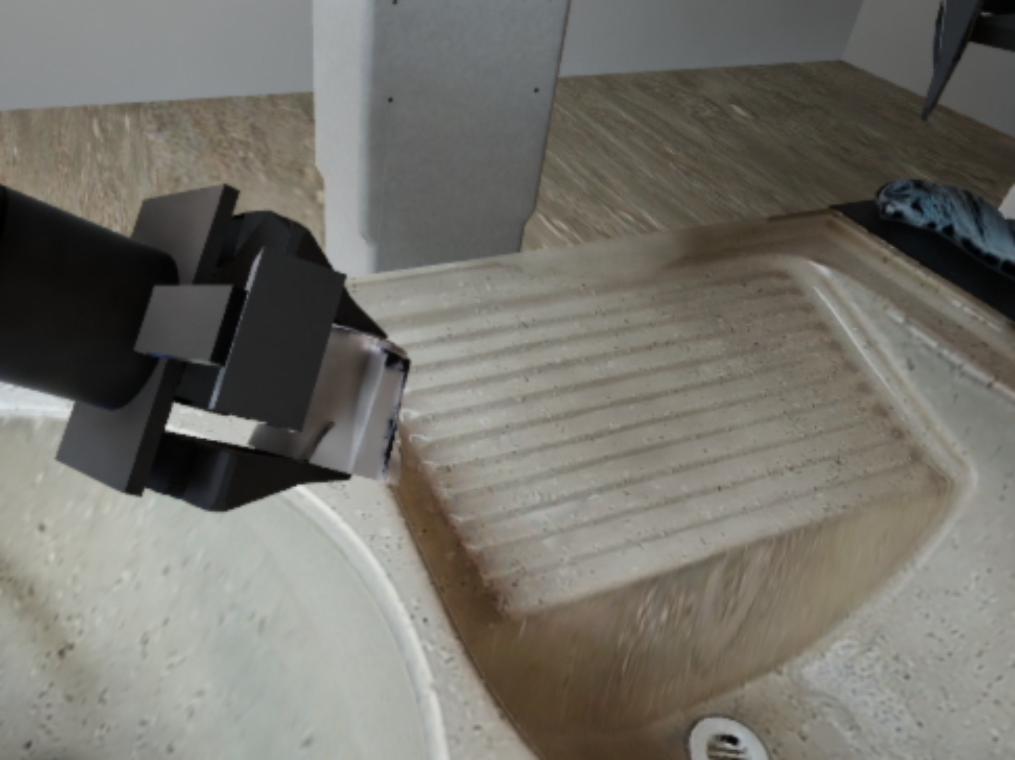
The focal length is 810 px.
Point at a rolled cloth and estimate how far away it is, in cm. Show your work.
Location: (993, 241)
Edge pixels: (969, 254), (991, 204)
Size in pixels = sqrt((991 - 969)**2 + (254 - 204)**2) = 55 px
Real size ~ 4.9 cm
Depth = focal length * real size / size in pixels = 810 * 4.9 / 55 = 72.2 cm
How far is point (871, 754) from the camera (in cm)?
58.2
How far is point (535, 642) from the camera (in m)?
0.505
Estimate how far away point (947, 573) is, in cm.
62.3
